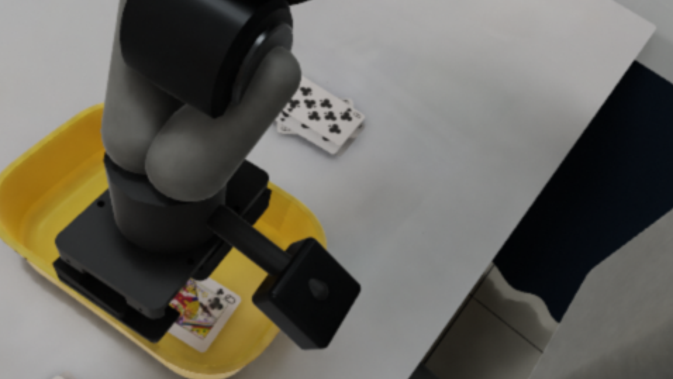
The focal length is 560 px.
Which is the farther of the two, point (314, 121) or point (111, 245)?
point (314, 121)

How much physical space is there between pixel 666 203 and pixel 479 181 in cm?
59.4

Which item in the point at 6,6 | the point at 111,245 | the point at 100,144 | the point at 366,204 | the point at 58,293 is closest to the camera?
the point at 111,245

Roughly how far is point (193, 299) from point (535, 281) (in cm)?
105.7

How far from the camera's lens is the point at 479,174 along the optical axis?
598 millimetres

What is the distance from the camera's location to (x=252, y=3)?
0.212 m

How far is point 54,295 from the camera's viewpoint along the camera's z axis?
1.420 ft

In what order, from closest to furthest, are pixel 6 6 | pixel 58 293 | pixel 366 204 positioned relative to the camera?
pixel 58 293
pixel 366 204
pixel 6 6

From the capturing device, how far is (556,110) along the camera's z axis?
2.237ft

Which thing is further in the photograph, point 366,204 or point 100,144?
point 366,204

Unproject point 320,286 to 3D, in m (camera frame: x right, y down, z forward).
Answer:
(-0.008, 0.048, 0.278)

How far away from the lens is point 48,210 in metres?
0.465

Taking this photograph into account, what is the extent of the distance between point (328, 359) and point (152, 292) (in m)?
0.218

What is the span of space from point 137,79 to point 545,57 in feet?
2.054

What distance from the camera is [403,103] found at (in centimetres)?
63.2

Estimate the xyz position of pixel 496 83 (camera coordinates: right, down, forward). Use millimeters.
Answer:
(193, -128, 685)

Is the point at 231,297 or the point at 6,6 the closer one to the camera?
the point at 231,297

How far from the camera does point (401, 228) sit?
1.765 ft

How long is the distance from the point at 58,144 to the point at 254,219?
210 mm

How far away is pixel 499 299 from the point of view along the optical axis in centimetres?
138.5

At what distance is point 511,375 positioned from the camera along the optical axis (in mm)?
1282

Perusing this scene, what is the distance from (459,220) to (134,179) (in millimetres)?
375

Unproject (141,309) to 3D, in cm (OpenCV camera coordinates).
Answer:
(-9.5, 5.9, 27.3)
